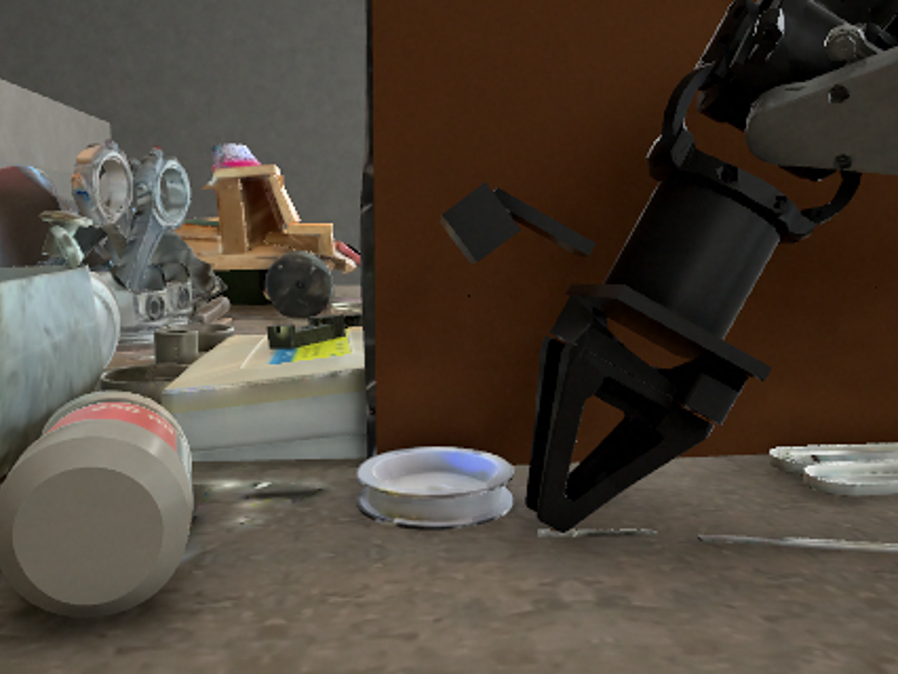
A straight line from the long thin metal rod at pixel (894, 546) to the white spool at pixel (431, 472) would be 22 cm long.
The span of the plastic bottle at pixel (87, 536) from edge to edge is 6 cm.
